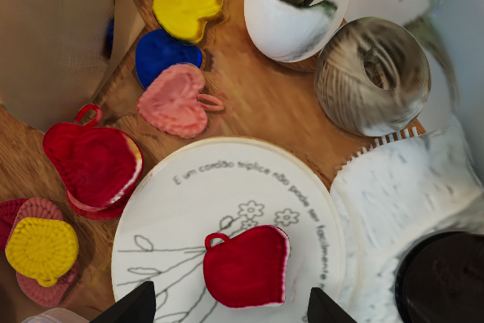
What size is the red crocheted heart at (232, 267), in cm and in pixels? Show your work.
True span: about 5.2 cm
Endpoints: (203, 270), (287, 264)
Span in pixels = sqrt((287 - 203)^2 + (270 - 264)^2) = 84 px
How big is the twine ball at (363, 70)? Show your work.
True span: about 7.0 cm
Endpoints: (325, 42), (420, 113)
Span in pixels = sqrt((420 - 325)^2 + (113 - 42)^2) = 119 px
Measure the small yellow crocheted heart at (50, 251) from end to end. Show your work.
True span: about 4.4 cm
Endpoints: (13, 230), (72, 264)
Span in pixels = sqrt((72 - 13)^2 + (264 - 230)^2) = 68 px
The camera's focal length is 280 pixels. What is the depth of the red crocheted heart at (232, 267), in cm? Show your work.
Depth = focal length * true span / span in pixels = 280 * 5.2 / 84 = 17.3 cm
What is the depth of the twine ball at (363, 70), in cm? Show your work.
Depth = focal length * true span / span in pixels = 280 * 7.0 / 119 = 16.5 cm
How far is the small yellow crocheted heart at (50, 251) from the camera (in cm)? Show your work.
Depth = focal length * true span / span in pixels = 280 * 4.4 / 68 = 18.1 cm
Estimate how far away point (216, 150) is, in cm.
18.6
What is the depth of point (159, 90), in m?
0.189
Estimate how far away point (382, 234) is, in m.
0.191
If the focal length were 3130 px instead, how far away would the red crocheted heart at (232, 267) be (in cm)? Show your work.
Depth = focal length * true span / span in pixels = 3130 * 5.2 / 84 = 193.8 cm
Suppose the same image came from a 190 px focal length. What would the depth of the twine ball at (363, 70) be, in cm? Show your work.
Depth = focal length * true span / span in pixels = 190 * 7.0 / 119 = 11.2 cm
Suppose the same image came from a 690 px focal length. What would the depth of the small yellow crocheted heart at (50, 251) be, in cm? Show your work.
Depth = focal length * true span / span in pixels = 690 * 4.4 / 68 = 44.6 cm
